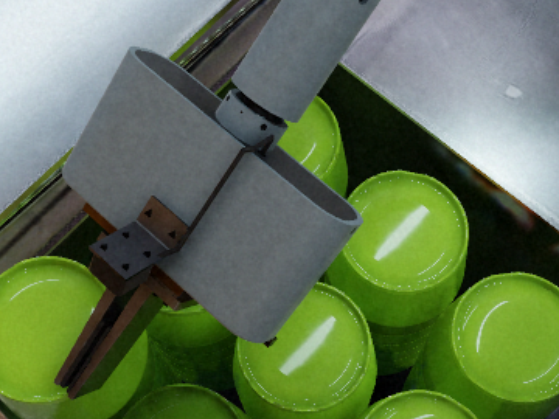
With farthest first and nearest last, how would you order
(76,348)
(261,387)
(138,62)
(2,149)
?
(261,387)
(2,149)
(76,348)
(138,62)

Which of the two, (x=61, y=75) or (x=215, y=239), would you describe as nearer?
(x=215, y=239)

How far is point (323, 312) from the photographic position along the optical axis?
652mm

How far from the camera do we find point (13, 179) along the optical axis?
0.591 metres

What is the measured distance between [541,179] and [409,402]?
0.627ft

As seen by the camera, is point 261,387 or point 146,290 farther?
point 261,387

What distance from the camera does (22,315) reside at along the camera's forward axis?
57.5cm

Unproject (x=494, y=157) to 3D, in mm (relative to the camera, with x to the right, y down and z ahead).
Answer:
(158, -38, 693)

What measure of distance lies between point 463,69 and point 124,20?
26.2cm

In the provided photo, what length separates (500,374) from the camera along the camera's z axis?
64.2 centimetres

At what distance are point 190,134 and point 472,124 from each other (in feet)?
0.958

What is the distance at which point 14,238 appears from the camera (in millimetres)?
681

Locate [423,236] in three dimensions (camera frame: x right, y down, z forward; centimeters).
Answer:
(10.3, 2.0, 67.3)

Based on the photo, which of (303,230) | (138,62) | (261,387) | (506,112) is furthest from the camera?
(506,112)

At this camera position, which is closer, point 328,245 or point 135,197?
point 328,245

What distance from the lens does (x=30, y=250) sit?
677 millimetres

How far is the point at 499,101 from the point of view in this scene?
710mm

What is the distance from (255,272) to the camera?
47.4 cm

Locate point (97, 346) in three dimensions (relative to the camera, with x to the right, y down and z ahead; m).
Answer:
(-0.104, 0.078, 0.527)

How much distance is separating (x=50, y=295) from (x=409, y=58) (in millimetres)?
332

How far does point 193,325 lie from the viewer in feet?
2.225

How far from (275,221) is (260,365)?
0.201 metres

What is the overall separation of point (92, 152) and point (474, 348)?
30.4cm
